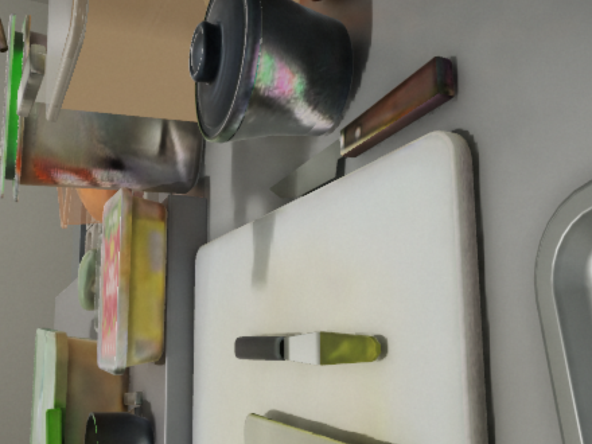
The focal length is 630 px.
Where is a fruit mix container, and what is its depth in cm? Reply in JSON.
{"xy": [117, 302], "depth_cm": 57.8}
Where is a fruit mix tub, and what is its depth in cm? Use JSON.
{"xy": [140, 300], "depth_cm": 59.2}
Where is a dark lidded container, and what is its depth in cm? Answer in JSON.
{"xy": [295, 42], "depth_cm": 36.0}
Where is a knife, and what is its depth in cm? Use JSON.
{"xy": [380, 123], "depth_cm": 33.9}
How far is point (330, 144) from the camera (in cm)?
41.3
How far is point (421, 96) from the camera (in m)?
0.307
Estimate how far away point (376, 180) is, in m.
0.336
